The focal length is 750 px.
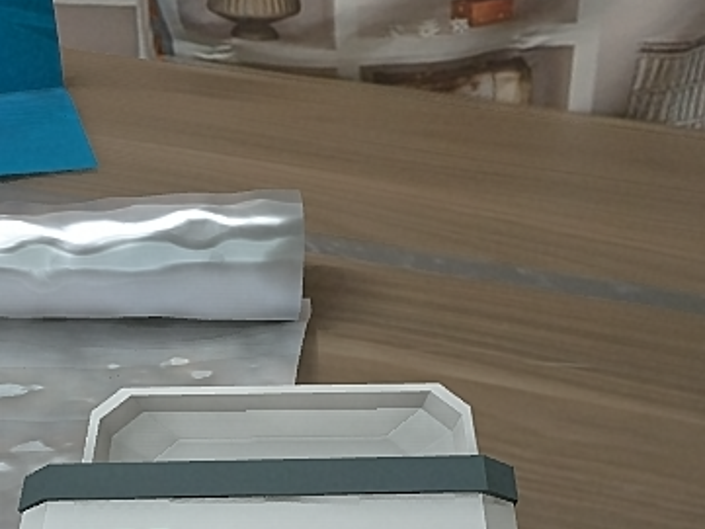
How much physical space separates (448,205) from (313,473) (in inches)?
15.57

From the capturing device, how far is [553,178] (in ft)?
1.703

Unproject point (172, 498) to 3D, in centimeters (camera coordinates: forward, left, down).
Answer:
(8.9, 2.1, 2.8)

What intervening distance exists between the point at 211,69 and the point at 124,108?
10.9cm

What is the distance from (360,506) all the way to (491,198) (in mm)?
415

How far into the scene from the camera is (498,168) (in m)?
0.525

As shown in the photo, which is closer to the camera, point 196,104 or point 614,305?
point 614,305

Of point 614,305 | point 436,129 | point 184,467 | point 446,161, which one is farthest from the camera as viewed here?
point 436,129

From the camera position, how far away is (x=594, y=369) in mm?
356

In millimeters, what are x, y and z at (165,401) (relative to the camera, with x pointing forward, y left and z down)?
(121, 31, 22)

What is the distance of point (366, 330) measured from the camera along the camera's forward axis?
14.35 inches

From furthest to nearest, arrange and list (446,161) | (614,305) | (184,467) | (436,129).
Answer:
(436,129) > (446,161) > (614,305) > (184,467)

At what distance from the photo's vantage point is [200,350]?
323mm

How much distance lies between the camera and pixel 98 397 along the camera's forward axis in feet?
0.936

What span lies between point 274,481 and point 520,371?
0.276m

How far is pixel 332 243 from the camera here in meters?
0.427

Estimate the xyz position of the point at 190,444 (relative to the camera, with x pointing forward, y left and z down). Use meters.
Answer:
(0.123, 0.027, 0.029)

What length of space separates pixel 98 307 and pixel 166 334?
3.4cm

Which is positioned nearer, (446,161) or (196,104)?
(446,161)

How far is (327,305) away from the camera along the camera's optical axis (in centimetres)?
37.9

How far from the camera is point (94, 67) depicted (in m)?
0.624

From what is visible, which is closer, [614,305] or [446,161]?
[614,305]

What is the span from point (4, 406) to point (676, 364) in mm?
297
